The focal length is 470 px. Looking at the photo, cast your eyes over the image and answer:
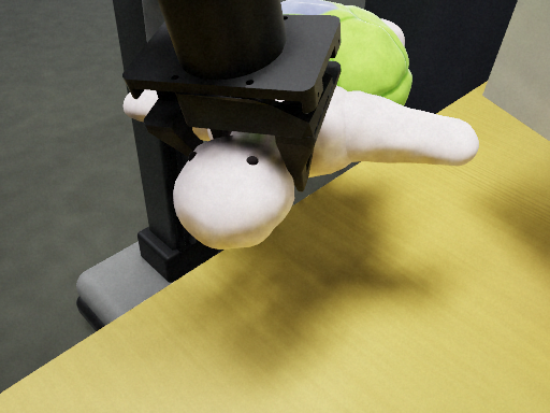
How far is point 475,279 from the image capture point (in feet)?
1.474

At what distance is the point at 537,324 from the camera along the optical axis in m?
0.414

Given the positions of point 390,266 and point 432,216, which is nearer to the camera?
point 390,266

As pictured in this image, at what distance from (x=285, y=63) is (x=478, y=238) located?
1.148 ft

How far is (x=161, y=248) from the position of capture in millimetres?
1107

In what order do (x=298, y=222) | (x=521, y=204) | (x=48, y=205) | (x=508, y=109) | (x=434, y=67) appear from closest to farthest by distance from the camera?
(x=508, y=109)
(x=298, y=222)
(x=521, y=204)
(x=48, y=205)
(x=434, y=67)

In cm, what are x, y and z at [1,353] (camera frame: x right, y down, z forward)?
(-68.3, 36.6, 118.4)

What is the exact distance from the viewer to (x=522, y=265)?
0.467 m

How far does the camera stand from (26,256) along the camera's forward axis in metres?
1.427

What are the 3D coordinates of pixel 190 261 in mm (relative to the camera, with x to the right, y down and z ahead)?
(-205, 134, 1150)

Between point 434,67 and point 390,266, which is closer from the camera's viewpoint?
point 390,266

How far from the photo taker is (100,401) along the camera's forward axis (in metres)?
0.340

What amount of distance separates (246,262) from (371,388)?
6.23 inches

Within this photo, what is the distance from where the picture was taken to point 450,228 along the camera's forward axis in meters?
0.501

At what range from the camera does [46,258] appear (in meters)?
1.425

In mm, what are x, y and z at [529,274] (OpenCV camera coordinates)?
(245, 66, 457)

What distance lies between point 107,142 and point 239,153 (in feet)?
5.863

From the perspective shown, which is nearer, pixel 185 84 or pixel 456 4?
pixel 185 84

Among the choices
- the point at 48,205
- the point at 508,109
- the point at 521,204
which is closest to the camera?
the point at 508,109

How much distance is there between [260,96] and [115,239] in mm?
1381

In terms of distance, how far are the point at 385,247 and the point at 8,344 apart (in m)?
1.117

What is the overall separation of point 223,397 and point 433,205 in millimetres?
313

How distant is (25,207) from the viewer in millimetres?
1590
